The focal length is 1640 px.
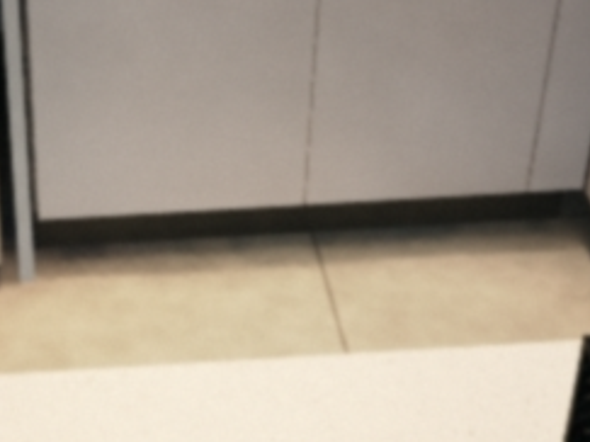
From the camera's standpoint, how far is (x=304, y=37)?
188.0 cm

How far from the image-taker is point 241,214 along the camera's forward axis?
82.03 inches

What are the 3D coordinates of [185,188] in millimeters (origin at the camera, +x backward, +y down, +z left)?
(-1973, -39, 131)

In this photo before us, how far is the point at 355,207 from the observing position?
2106 millimetres

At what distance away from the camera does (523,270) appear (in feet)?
6.798

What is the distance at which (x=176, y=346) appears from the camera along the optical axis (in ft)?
6.295

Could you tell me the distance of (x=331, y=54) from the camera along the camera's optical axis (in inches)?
74.78

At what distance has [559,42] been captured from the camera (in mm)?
1941

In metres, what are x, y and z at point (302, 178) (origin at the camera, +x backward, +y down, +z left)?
(-1.993, -0.051, -0.008)

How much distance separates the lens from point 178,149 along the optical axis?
6.361 ft

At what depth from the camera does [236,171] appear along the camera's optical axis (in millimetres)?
1971

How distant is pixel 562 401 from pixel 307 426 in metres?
0.105

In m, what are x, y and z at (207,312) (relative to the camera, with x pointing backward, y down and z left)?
(-1.973, 0.109, 0.104)
